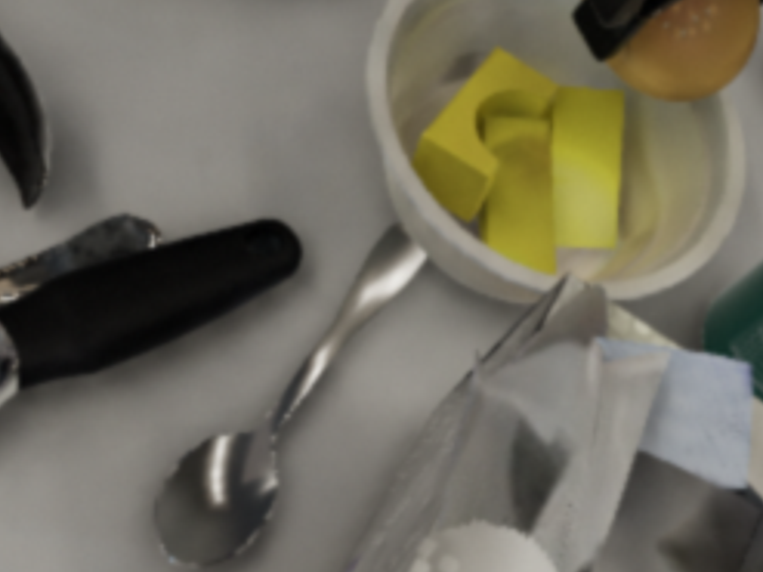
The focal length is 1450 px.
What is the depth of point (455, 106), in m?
0.556
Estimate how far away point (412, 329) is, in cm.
55.6
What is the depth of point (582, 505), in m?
0.398
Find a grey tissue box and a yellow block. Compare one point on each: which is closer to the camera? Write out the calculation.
Grey tissue box: at (631, 536), depth ≈ 46.7 cm
Yellow block: at (591, 162), depth ≈ 59.0 cm
Depths: 46.7 < 59.0
Answer: grey tissue box
